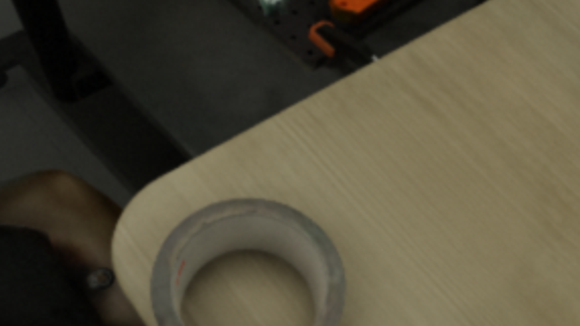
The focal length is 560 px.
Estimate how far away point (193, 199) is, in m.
0.344
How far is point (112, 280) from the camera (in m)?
0.563
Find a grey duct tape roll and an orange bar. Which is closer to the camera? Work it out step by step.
Grey duct tape roll: at (327, 278), depth ≈ 28.4 cm
Orange bar: at (343, 5), depth ≈ 60.3 cm
Depths: 28.4 < 60.3
Answer: grey duct tape roll
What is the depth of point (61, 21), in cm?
49.5
